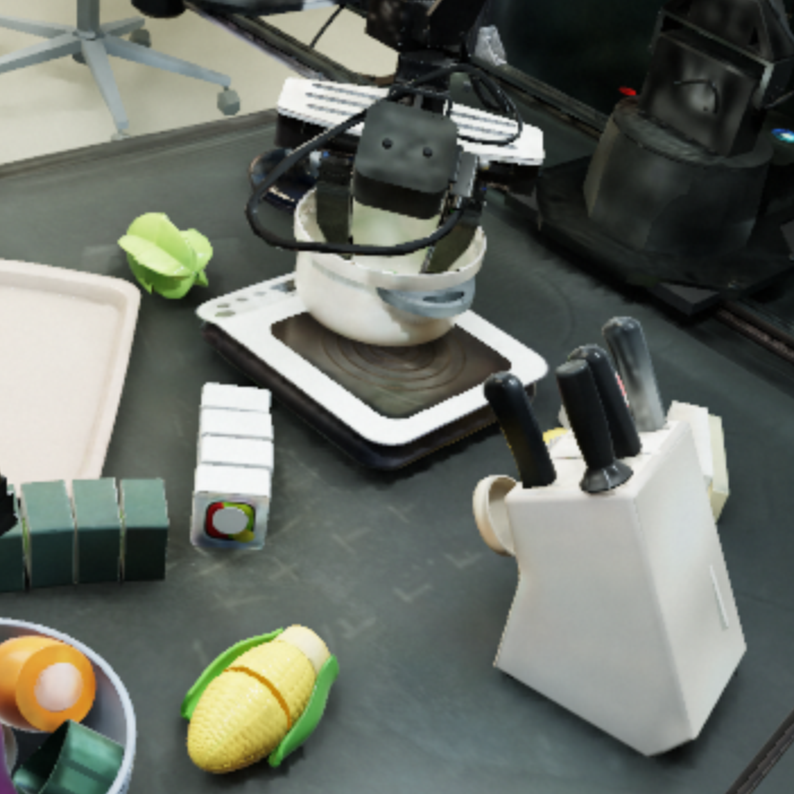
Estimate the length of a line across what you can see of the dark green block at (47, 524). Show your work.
Actual span ≈ 4.9 cm
Edge pixels: (44, 482), (52, 585)
Span in pixels = √((52 − 44)² + (585 − 482)²) = 103 px
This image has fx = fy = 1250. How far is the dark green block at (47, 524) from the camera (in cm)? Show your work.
Distance = focal length × actual span ÷ span in pixels = 1250 × 4.9 ÷ 103 = 59.5 cm
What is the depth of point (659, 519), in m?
0.536
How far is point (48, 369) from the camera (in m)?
0.725
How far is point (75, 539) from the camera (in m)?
0.590
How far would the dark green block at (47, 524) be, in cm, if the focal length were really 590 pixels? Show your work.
Distance = focal length × actual span ÷ span in pixels = 590 × 4.9 ÷ 103 = 28.1 cm
